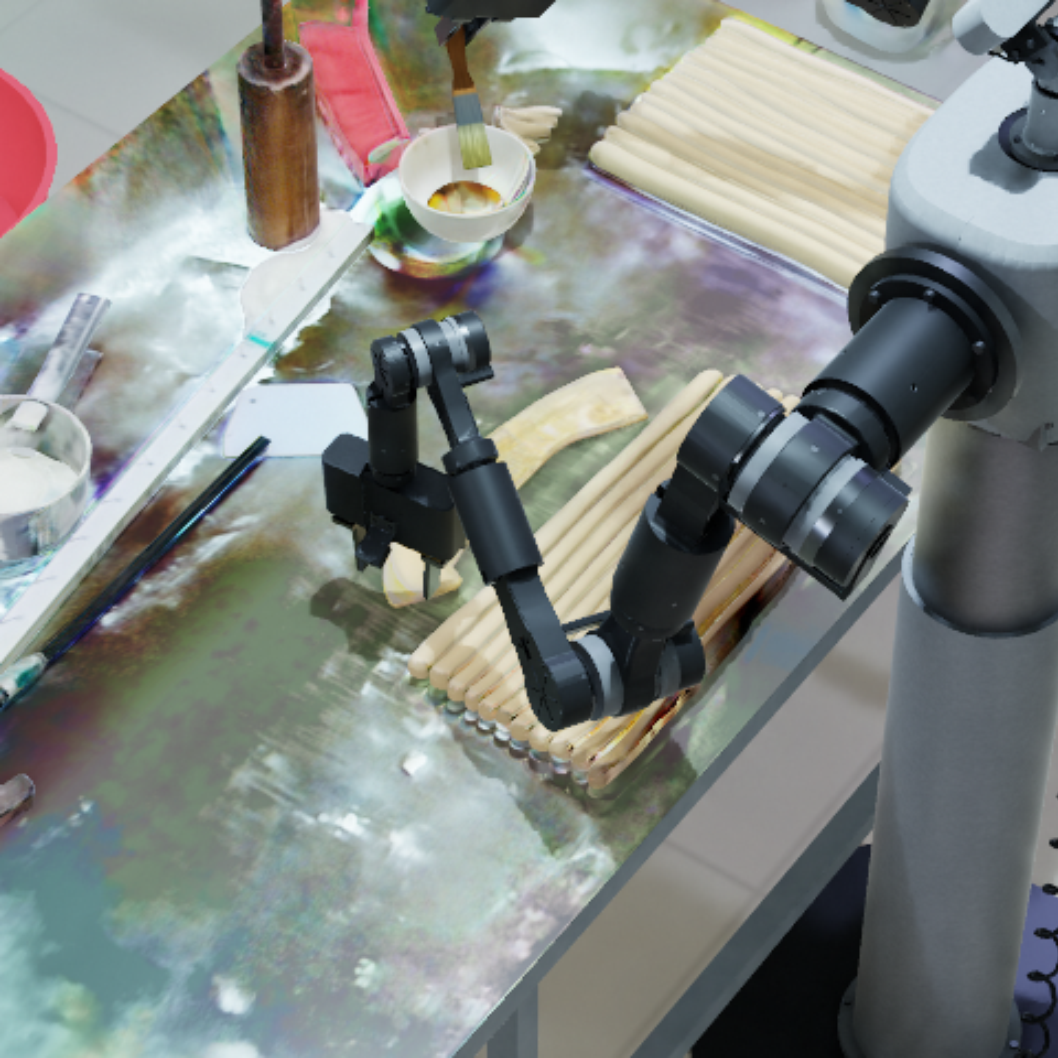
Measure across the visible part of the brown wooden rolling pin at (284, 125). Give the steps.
Actual span ≈ 7.9 cm
Edge pixels: (240, 128), (314, 123)
Apparent span = sqrt((314 - 240)^2 + (128 - 123)^2) = 74 px
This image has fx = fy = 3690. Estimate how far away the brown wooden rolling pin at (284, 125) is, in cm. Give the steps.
Depth = focal length * actual span / apparent span = 3690 * 7.9 / 74 = 393.9 cm
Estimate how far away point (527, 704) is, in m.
3.584
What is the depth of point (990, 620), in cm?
363.3
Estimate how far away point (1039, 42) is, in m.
3.158
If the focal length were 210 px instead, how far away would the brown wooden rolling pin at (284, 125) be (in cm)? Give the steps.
Depth = focal length * actual span / apparent span = 210 * 7.9 / 74 = 22.4 cm
